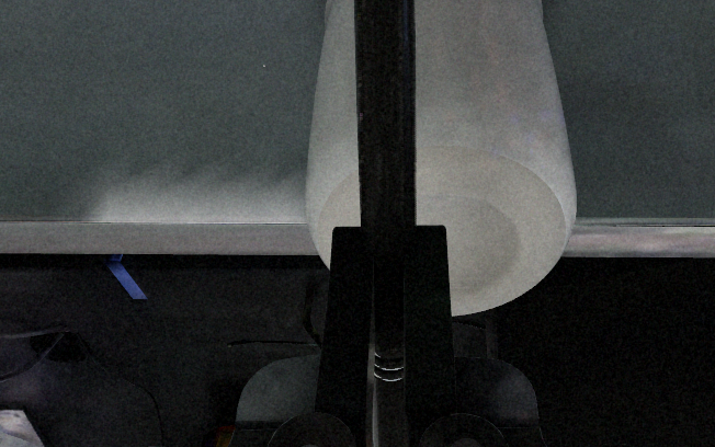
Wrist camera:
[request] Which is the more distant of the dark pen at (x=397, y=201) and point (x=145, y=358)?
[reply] Point (x=145, y=358).
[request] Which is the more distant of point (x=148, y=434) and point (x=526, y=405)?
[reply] Point (x=148, y=434).
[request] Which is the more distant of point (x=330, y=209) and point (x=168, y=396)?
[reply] Point (x=168, y=396).
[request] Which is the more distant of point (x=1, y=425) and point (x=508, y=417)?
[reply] Point (x=1, y=425).
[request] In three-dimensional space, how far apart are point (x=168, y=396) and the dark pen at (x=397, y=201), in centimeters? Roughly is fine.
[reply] 146 cm.
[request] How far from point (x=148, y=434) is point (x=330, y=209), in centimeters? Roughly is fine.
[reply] 150 cm.
